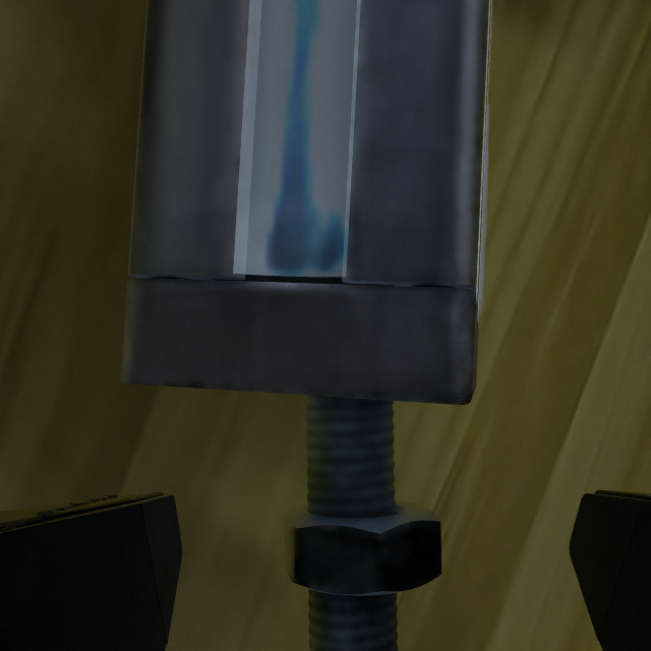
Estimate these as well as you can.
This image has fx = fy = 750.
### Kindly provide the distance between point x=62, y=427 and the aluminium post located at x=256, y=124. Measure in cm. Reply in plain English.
The estimated distance from the aluminium post located at x=256, y=124 to point x=62, y=427 is 16.3 centimeters.

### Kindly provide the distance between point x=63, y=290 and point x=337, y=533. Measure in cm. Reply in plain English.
The estimated distance from point x=337, y=533 to point x=63, y=290 is 14.2 centimeters.

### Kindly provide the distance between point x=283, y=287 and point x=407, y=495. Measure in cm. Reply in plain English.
The estimated distance from point x=407, y=495 to point x=283, y=287 is 19.4 centimeters.

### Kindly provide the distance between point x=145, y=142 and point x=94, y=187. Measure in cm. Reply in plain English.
The estimated distance from point x=94, y=187 to point x=145, y=142 is 14.4 centimeters.

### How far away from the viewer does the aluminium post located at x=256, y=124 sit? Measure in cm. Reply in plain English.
The camera sees the aluminium post located at x=256, y=124 at a depth of 6.1 centimeters.

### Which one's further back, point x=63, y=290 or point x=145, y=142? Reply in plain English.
Looking at point x=63, y=290 and point x=145, y=142, the one further back is point x=63, y=290.

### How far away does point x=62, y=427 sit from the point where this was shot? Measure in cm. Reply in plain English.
The camera's distance to point x=62, y=427 comes out to 20.3 centimeters.

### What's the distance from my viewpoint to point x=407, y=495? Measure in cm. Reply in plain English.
The camera is separated from point x=407, y=495 by 24.3 centimeters.

